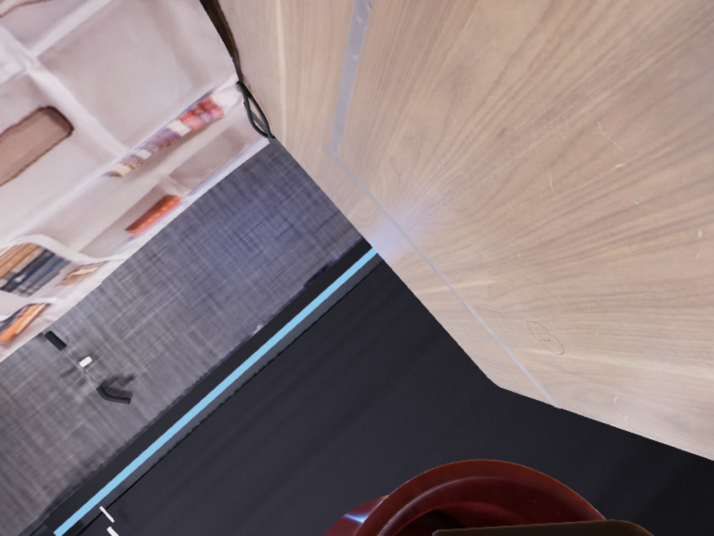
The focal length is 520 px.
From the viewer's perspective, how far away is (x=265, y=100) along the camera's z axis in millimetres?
789

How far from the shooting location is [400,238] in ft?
2.413

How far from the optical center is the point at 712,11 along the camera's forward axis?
7.40 inches

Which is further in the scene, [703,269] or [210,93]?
[210,93]

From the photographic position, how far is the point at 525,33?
26.8 cm

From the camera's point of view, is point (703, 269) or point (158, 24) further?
point (158, 24)

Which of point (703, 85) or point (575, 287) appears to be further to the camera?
point (575, 287)

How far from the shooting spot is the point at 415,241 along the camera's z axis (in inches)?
27.06

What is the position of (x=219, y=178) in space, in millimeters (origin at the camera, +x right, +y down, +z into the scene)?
(-289, -189, 1094)

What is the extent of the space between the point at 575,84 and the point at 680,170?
6.6 centimetres

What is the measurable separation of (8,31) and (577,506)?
0.556 metres

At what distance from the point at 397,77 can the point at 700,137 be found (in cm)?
23.5

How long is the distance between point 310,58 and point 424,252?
11.32 inches

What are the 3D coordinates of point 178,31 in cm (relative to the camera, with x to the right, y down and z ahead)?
(-21.0, -27.7, 60.9)

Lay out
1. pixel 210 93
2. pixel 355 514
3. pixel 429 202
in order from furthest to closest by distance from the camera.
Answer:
pixel 210 93 → pixel 429 202 → pixel 355 514

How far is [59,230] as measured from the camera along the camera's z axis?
2.755 ft

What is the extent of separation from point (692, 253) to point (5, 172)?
669mm

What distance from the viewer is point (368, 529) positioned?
0.415 feet

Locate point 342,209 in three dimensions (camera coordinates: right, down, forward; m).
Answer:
(-0.025, -0.100, 0.898)

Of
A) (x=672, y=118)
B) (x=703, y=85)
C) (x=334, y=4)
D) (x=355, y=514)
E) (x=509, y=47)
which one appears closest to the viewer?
(x=355, y=514)

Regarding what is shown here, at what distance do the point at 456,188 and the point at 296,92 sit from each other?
28.0 cm

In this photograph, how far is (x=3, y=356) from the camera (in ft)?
3.521

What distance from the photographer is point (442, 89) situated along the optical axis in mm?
370
